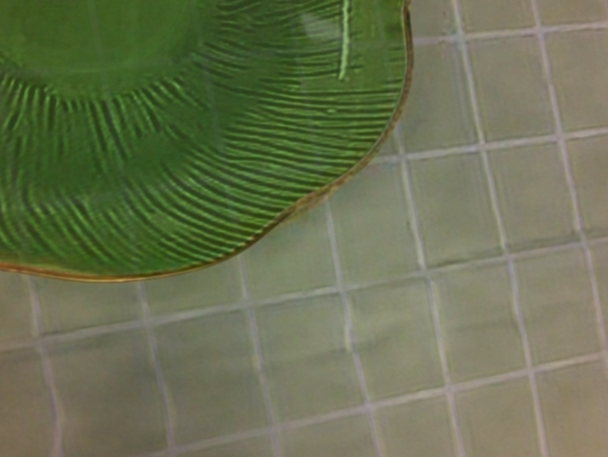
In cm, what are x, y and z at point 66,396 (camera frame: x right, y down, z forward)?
(-7.9, 5.6, 31.3)

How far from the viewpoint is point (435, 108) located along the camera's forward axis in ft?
1.214

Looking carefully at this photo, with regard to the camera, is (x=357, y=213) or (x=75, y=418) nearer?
(x=75, y=418)

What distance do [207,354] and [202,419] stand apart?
0.073ft

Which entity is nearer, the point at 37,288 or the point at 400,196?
the point at 37,288

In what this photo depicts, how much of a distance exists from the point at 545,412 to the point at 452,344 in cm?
4.8

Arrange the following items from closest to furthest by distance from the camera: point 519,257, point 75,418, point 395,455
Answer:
point 75,418
point 395,455
point 519,257

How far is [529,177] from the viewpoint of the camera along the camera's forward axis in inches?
14.96

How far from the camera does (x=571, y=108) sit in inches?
15.36

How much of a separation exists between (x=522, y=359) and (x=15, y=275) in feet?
0.636

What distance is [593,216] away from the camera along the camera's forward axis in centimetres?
38.8

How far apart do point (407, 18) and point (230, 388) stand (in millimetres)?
142

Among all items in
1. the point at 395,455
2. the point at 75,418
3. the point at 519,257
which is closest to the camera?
the point at 75,418

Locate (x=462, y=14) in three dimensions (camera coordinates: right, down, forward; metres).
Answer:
(0.063, -0.085, 0.378)

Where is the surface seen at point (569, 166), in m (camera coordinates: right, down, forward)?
(0.107, -0.025, 0.387)

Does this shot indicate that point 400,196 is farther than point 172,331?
Yes

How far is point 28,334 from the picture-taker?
311 mm

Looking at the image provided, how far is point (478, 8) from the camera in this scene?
381 mm

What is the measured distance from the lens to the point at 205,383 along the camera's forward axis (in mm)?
328

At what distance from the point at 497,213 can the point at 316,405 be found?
0.105m

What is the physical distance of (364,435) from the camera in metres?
0.346

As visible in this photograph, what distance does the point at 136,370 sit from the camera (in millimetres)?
321
